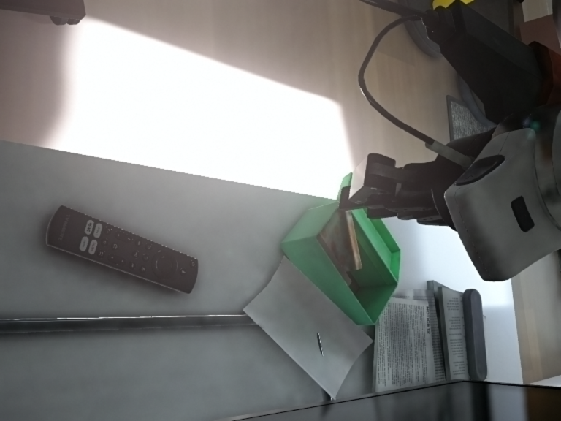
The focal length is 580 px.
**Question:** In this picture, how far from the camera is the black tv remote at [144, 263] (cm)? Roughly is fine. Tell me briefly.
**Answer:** Its depth is about 56 cm.

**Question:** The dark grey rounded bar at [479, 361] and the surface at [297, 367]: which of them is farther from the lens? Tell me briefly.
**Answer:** It's the dark grey rounded bar at [479, 361].

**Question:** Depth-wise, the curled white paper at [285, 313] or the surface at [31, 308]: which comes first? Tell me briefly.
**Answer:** The surface at [31, 308], I think.

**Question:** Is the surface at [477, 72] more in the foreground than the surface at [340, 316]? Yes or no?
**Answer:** yes

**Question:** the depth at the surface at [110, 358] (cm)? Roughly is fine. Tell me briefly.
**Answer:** It's about 54 cm away.

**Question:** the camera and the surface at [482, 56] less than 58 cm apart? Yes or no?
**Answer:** yes

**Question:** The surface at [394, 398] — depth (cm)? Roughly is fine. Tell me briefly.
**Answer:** Somewhere near 67 cm.

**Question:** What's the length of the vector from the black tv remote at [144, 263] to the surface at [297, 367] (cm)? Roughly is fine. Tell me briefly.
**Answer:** It's about 24 cm.

